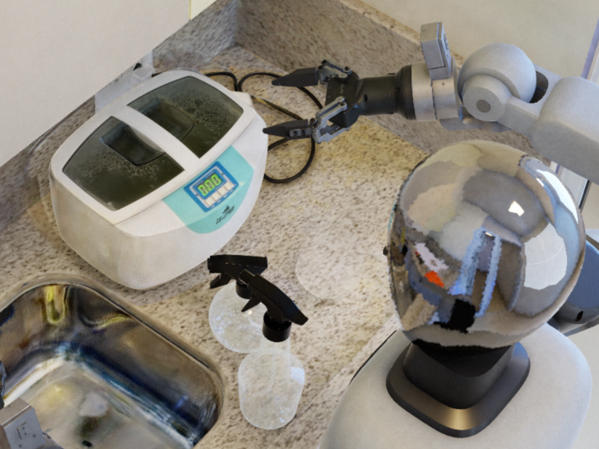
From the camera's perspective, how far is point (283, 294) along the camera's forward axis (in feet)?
5.90

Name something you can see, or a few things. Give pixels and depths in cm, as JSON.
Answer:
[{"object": "white ultrasonic cleaner", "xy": [178, 219], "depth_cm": 196.9}, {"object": "clear spray bottle", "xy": [277, 368], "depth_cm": 187.0}]

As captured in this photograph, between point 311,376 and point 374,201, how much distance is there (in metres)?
0.33

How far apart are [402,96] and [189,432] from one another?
1.918 ft

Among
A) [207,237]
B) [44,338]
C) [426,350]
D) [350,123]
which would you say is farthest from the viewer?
[44,338]

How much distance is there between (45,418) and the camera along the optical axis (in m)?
2.15

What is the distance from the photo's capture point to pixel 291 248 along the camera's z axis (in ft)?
7.04

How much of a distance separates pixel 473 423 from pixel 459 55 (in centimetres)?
84.3

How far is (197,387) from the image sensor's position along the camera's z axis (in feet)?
6.80

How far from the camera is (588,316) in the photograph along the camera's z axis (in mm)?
1615

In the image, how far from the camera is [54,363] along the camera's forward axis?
2.20m

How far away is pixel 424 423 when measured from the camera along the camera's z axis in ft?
4.71

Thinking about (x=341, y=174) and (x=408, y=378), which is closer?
(x=408, y=378)

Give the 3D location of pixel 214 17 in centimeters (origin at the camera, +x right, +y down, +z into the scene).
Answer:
(-12.9, -31.4, 231.5)

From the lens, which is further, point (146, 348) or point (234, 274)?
point (146, 348)

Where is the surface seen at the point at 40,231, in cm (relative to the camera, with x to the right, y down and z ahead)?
(-36.2, 1.0, 213.2)

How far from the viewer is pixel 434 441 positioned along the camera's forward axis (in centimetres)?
142.3

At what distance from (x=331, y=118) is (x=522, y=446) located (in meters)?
0.61
